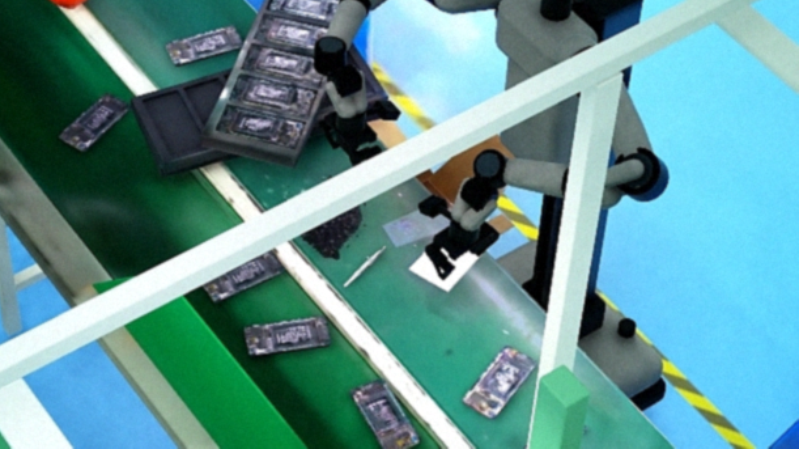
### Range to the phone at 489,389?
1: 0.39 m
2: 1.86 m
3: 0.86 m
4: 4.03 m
4

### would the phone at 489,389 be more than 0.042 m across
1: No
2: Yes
2

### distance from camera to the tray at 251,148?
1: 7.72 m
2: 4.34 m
2

